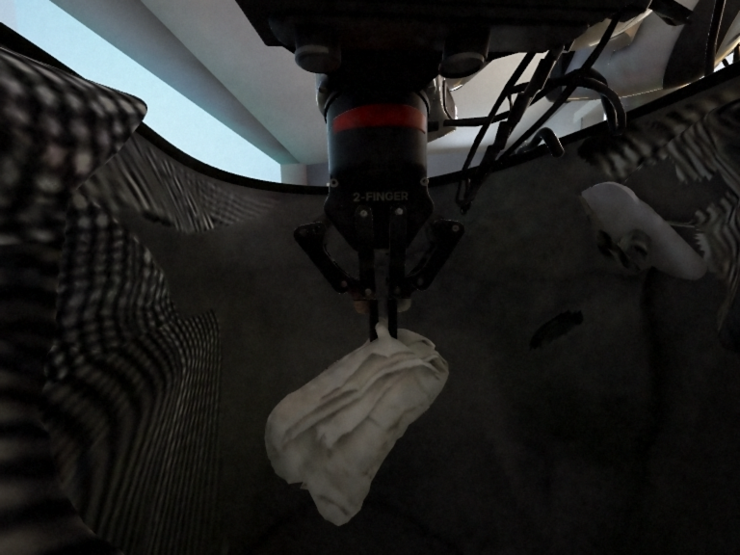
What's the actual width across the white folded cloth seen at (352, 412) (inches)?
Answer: 2.7
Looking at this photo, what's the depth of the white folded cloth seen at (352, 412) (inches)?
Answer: 5.3
